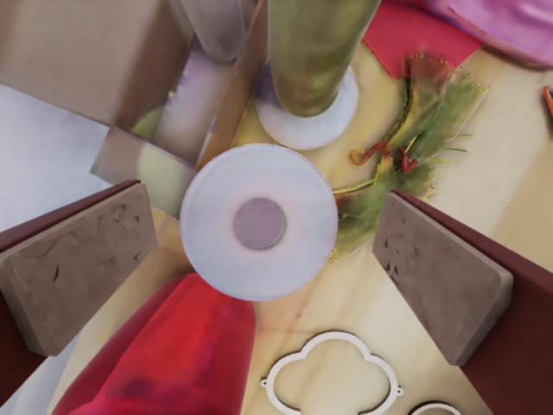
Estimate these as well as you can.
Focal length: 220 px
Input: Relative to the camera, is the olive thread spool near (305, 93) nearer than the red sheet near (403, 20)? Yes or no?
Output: yes
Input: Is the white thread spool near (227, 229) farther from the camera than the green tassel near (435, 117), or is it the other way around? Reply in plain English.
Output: The green tassel lies farther out.
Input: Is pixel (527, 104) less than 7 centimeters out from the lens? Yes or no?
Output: no
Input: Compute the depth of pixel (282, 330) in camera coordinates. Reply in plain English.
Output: It's 15.7 centimeters away.
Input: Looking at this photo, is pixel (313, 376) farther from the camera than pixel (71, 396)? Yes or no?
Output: yes
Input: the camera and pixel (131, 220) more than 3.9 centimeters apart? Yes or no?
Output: yes
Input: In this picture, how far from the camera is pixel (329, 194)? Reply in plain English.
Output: It's 8.2 centimeters away.
